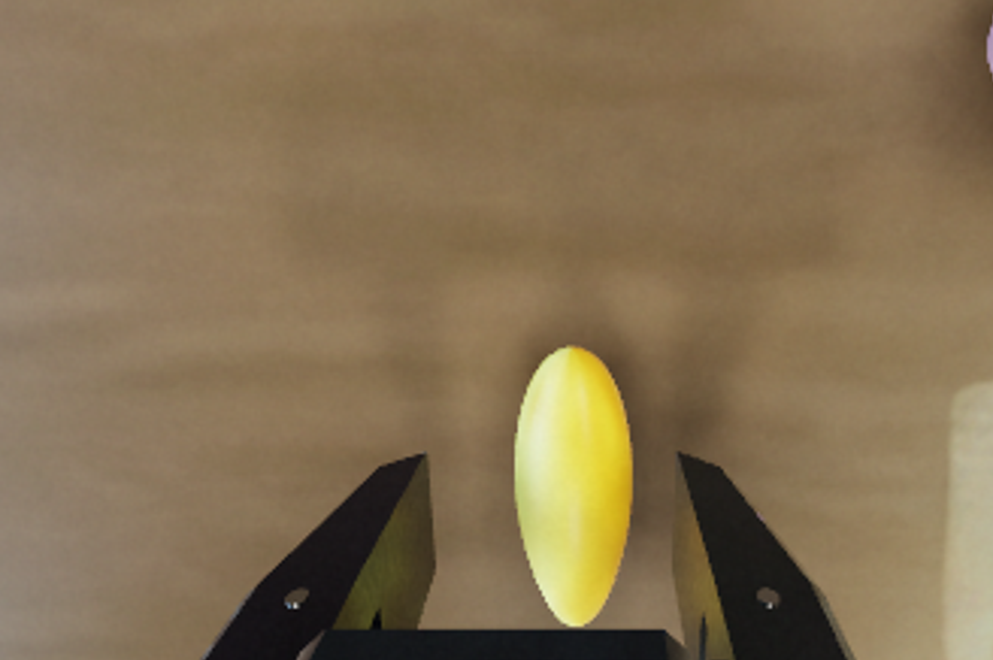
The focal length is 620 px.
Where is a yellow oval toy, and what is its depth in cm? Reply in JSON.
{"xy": [588, 495], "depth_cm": 10.8}
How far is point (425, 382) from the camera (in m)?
0.128
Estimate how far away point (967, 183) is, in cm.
11.6
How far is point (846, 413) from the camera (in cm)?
12.9
